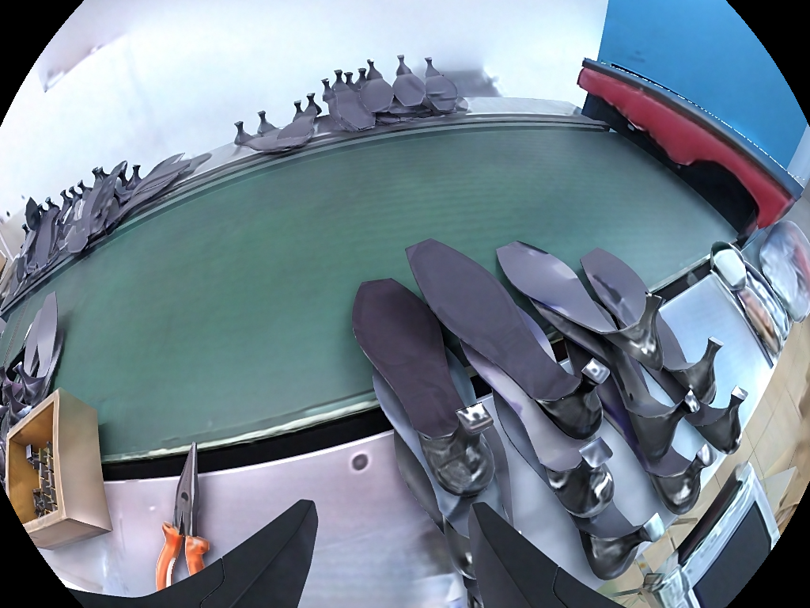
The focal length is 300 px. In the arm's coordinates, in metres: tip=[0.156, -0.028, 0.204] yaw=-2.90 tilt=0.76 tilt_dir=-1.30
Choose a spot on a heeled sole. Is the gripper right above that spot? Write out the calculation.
Heeled sole: at (427, 396)
Going straight down, the gripper lands at: (406, 506)
Offset right in the picture ≈ 0.016 m
Offset up in the picture ≈ 0.083 m
Picture right, in the arm's axes = (cos(yaw), sin(yaw)) = (cos(-2.90), sin(-2.90)) = (-0.971, -0.239)
Picture up, in the arm's axes = (-sin(yaw), cos(yaw)) = (0.239, -0.971)
Move = offset right × picture right + offset up × picture up = 0.016 × (-0.971, -0.239) + 0.083 × (0.239, -0.971) = (0.004, -0.084) m
Goal = tip + move = (0.156, -0.028) + (0.004, -0.084) = (0.160, -0.112) m
Length of the move = √(0.004² + (-0.084)²) = 0.084 m
Lined up (within 0.02 m)? 0.084 ≥ 0.02, so no
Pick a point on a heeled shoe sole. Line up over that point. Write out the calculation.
Heeled shoe sole: at (655, 416)
Going straight down, the gripper lands at: (406, 506)
Offset right in the picture ≈ 0.202 m
Offset up in the picture ≈ 0.037 m
Picture right, in the arm's axes = (cos(yaw), sin(yaw)) = (cos(-2.90), sin(-2.90)) = (-0.971, -0.239)
Picture up, in the arm's axes = (-sin(yaw), cos(yaw)) = (0.239, -0.971)
Move = offset right × picture right + offset up × picture up = 0.202 × (-0.971, -0.239) + 0.037 × (0.239, -0.971) = (-0.187, -0.084) m
Goal = tip + move = (0.156, -0.028) + (-0.187, -0.084) = (-0.031, -0.112) m
Length of the move = √((-0.187)² + (-0.084)²) = 0.205 m
Lined up to begin with (within 0.02 m)? 0.205 ≥ 0.02, so no
